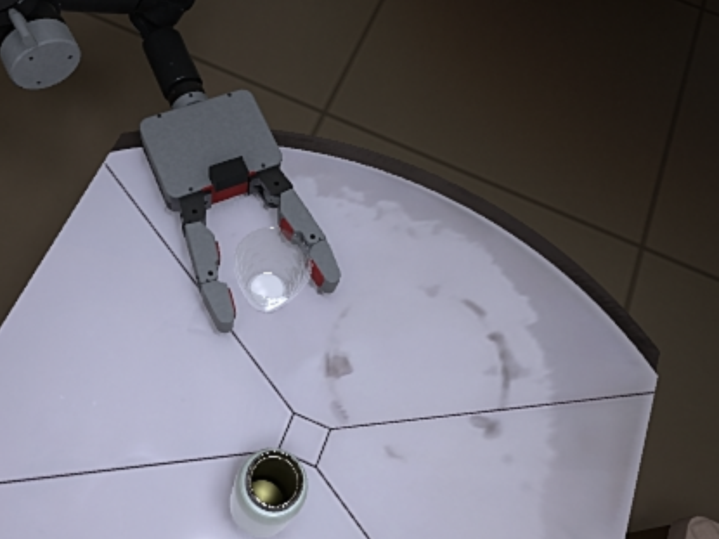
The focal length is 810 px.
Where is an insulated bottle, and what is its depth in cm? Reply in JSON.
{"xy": [259, 484], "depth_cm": 83.6}
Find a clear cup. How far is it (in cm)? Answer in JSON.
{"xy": [262, 281], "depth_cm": 93.6}
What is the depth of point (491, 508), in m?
0.85
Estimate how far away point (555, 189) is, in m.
1.91
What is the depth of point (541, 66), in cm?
207.6
